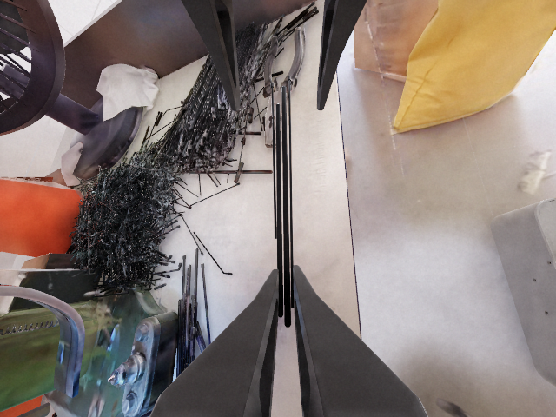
What's farther from the viewpoint: the black rod at <290, 264> or the spot at pixel <68, 255>? Answer: The spot at pixel <68, 255>.
Need the farther of the spot at pixel <51, 340> and the spot at pixel <447, 36> from the camera. Answer: The spot at pixel <447, 36>.
What's the distance from my viewpoint to the spot at pixel <35, 343> in cm? Roughly is fine. Answer: Approximately 20cm.
Depth of the spot at pixel <82, 228> minus depth of the spot at pixel <214, 43> in cm? Roughly is fine. Answer: Approximately 17cm.
How far do you reckon the black rod at <290, 264> is from the spot at pixel <447, 36> in cm? Roughly is fine. Answer: Approximately 94cm.
For this image, determine the depth of the spot at pixel <148, 333>. (Unit: cm) Roughly is fine. Answer: Approximately 20cm.
The spot at pixel <214, 43> from the spot at pixel <68, 255>, distance in cm? Roughly is fine. Answer: Approximately 36cm.
